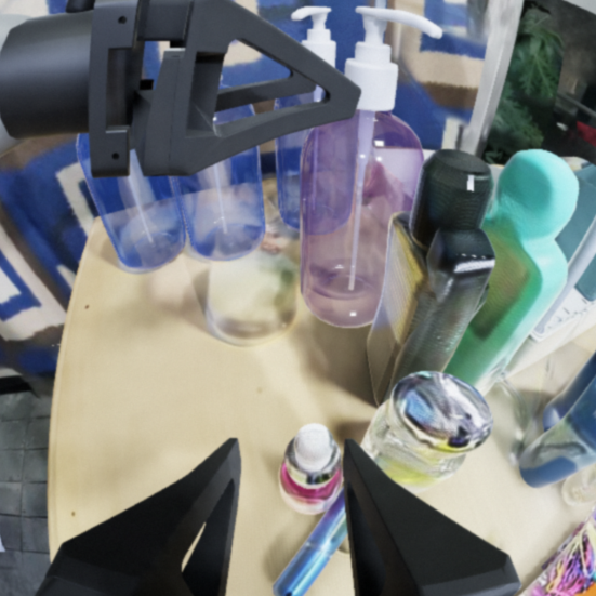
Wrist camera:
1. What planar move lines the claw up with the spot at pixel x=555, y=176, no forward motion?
9.9 centimetres to the right / 10.1 centimetres up.
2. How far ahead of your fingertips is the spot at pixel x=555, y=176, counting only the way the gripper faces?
1.9 centimetres.
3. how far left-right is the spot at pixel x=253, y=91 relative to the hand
2.2 centimetres to the left.
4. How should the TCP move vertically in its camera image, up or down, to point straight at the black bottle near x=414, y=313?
Up.
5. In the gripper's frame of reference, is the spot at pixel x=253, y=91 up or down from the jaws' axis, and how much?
14.3 centimetres up.
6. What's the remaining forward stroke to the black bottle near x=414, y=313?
3.5 centimetres.
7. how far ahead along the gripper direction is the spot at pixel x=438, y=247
2.7 centimetres.
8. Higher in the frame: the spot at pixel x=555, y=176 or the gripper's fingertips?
The spot at pixel x=555, y=176.
